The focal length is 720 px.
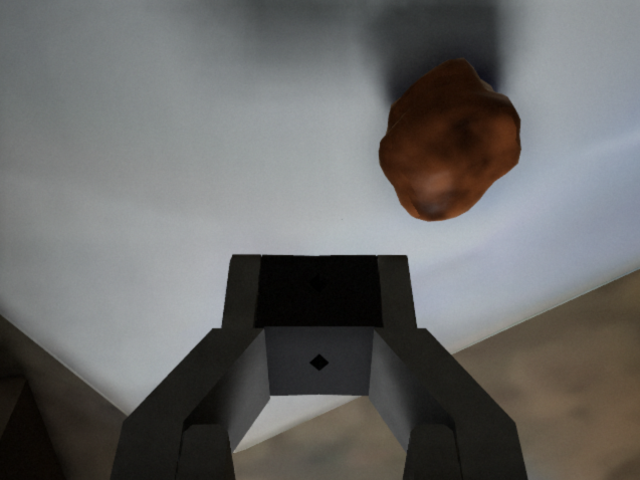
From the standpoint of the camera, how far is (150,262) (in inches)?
6.28

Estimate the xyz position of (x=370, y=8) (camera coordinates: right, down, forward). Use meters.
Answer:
(0.009, -0.041, 0.127)

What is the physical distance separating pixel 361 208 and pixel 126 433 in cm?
7.5

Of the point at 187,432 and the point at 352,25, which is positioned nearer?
the point at 187,432

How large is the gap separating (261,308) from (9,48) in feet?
0.23

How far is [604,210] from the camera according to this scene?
152mm

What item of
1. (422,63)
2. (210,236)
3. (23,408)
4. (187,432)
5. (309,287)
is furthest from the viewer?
(23,408)

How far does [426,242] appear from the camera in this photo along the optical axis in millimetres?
157

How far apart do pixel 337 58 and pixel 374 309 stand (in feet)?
0.16

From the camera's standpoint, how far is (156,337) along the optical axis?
6.80 inches

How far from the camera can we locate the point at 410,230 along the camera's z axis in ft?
0.51

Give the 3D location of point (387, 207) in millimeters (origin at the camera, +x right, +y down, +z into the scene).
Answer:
(14, -7, 151)

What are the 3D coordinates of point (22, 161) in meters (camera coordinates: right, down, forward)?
(-0.059, -0.016, 0.145)

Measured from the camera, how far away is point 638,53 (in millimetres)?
132

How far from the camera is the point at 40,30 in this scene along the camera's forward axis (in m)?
0.13

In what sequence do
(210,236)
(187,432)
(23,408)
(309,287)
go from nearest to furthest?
(187,432) → (309,287) → (210,236) → (23,408)

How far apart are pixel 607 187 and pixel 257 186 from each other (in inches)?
2.83

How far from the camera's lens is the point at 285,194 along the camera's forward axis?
149 mm

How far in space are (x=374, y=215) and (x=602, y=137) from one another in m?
0.05

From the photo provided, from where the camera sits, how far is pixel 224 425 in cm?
10.5

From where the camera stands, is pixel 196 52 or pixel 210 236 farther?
pixel 210 236

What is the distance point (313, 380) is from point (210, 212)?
5.1 cm

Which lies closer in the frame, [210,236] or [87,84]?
[87,84]
